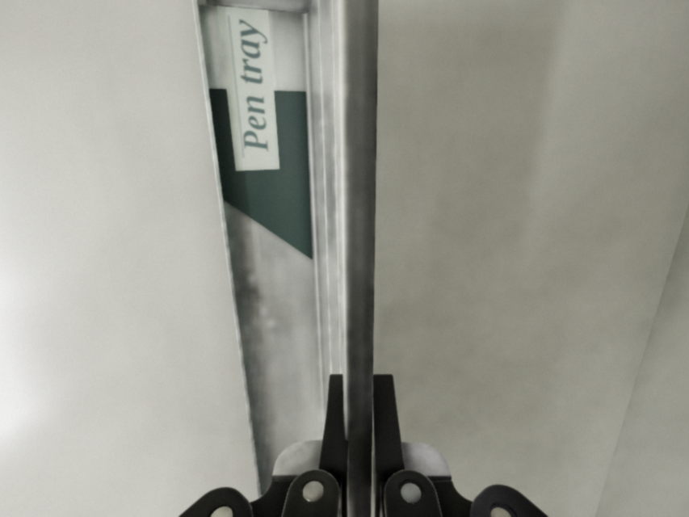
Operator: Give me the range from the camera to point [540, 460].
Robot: Around 25.7 centimetres.
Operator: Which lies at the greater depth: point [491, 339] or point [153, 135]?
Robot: Point [491, 339] sits farther back.
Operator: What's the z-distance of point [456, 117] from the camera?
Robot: About 17.5 centimetres from the camera.
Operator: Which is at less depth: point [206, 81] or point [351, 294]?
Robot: Point [351, 294], it seems.
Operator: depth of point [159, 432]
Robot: It's 20.6 centimetres away.
